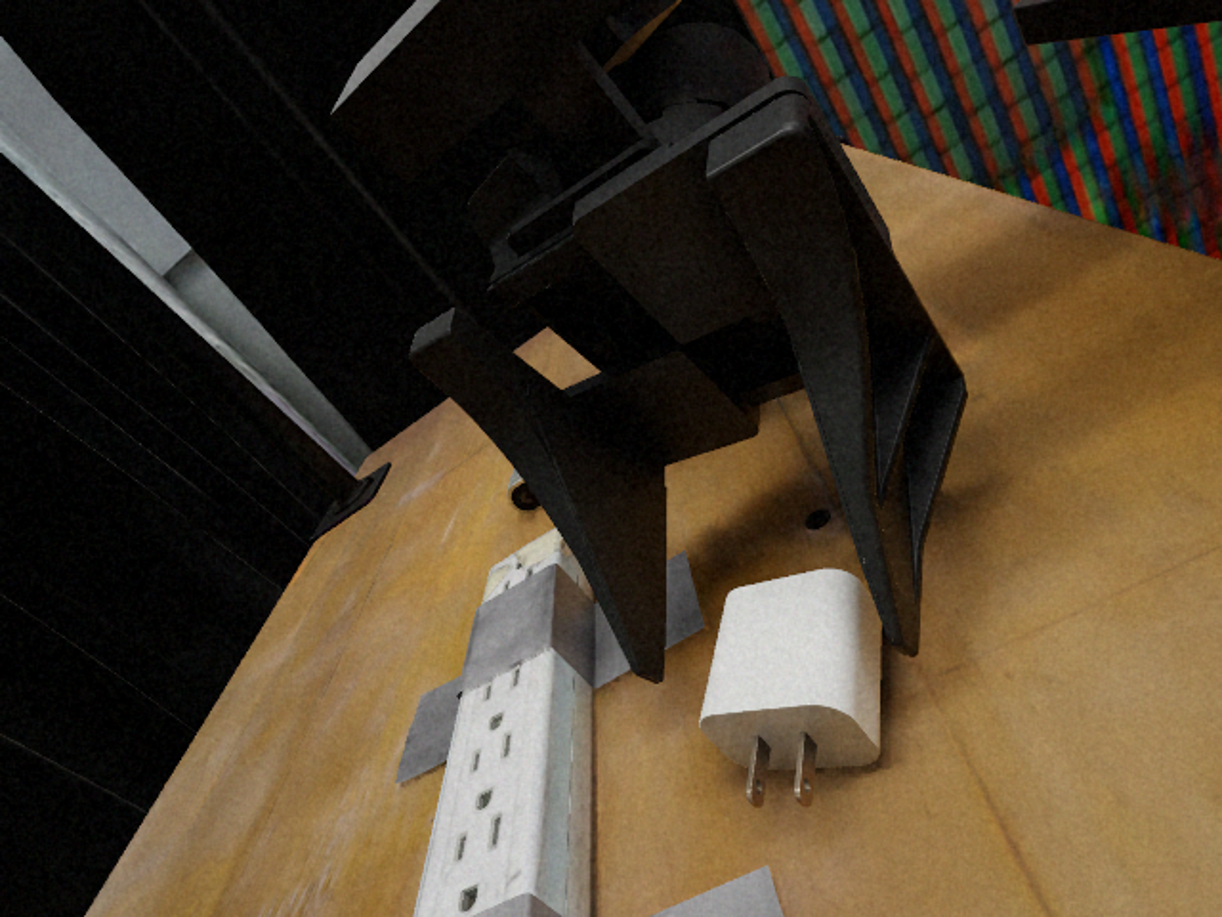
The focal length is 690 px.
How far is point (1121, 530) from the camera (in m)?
0.175
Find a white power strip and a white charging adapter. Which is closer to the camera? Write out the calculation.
White power strip: at (526, 753), depth ~ 20.9 cm
White charging adapter: at (818, 671), depth ~ 16.5 cm
Depths: 16.5 < 20.9
Closer: white charging adapter
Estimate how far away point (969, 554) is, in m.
0.198
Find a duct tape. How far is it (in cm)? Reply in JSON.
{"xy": [520, 627], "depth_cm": 26.2}
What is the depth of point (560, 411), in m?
0.212
